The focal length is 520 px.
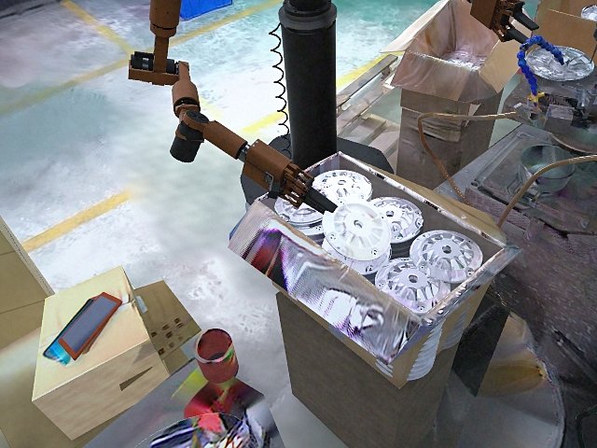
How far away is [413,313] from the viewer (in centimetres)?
89.3

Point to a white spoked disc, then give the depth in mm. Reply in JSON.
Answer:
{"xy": [461, 256], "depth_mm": 1004}

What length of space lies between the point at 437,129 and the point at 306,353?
931 mm

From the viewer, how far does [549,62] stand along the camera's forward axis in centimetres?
115.6

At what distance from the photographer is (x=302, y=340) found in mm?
1378

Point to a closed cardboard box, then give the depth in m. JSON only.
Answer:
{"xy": [71, 409], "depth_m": 1.176}

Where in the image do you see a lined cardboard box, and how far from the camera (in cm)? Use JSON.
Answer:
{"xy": [400, 331], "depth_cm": 88.2}

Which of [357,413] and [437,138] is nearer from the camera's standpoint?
[357,413]

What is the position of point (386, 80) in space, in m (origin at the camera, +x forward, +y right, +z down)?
(2.795, 0.474, -0.770)

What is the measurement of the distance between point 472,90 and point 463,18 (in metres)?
0.52

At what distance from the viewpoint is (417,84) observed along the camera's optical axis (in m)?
1.68

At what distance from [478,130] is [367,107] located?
0.81 meters

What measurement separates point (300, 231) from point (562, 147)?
2.693 ft

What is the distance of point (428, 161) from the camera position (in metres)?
1.96

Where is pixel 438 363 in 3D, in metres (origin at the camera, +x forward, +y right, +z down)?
(1.212, 0.327, 0.325)

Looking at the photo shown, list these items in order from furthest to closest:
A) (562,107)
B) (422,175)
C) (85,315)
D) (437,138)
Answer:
(422,175) > (437,138) > (85,315) > (562,107)

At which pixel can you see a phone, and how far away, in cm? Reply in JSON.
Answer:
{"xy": [78, 338], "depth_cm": 117.5}

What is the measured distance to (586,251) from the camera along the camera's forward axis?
1.21 metres

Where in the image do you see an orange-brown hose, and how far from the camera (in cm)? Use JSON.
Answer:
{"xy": [453, 117], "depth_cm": 114.6}

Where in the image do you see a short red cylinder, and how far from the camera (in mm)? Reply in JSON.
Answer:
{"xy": [220, 371], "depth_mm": 1022}

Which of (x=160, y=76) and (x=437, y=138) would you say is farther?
(x=437, y=138)

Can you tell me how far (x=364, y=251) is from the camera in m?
0.98

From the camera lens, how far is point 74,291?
1278 mm
